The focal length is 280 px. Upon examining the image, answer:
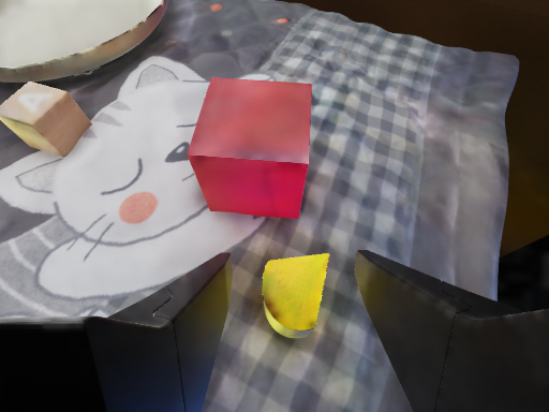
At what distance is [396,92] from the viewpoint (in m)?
0.203

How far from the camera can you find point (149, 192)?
0.161m

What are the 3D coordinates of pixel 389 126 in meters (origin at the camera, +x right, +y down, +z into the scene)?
(0.078, -0.054, 0.189)

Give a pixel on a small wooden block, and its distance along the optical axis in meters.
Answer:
(41,127), 0.157 meters

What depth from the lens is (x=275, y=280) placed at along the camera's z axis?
109 mm

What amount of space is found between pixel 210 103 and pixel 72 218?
10.1cm

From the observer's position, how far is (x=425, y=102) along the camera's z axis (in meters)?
0.200

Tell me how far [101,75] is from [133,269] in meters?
0.162

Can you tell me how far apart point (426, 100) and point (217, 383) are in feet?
0.713

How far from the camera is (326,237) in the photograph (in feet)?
0.493

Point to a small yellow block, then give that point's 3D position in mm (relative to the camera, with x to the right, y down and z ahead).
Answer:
(292, 302), at (7, 36, 105)

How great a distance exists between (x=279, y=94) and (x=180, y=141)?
7.9cm

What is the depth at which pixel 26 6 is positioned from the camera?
0.261m

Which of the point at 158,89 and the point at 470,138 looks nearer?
the point at 470,138

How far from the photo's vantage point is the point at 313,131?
186 millimetres

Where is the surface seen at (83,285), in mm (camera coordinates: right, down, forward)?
(-94, 39, 138)

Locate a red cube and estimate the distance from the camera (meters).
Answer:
[252,123], 0.123 meters

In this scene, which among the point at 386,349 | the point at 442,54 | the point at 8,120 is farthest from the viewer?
the point at 442,54

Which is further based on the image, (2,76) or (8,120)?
(2,76)

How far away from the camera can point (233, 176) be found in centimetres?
12.5
